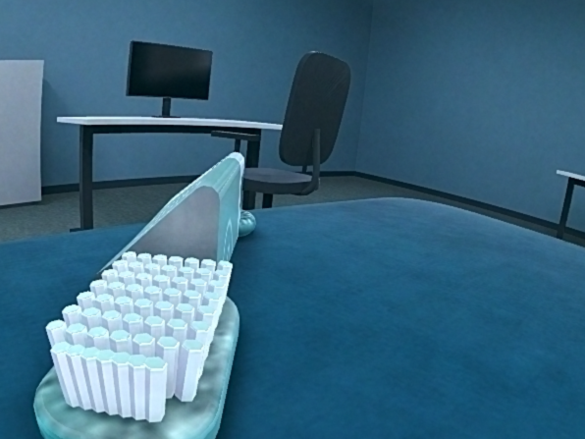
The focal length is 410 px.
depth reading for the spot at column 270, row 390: 83 millimetres
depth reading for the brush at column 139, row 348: 61 millimetres
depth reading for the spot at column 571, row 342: 113 millimetres
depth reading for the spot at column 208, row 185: 112 millimetres
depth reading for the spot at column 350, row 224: 236 millimetres
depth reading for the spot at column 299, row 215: 244 millimetres
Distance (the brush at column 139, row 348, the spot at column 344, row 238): 155 millimetres
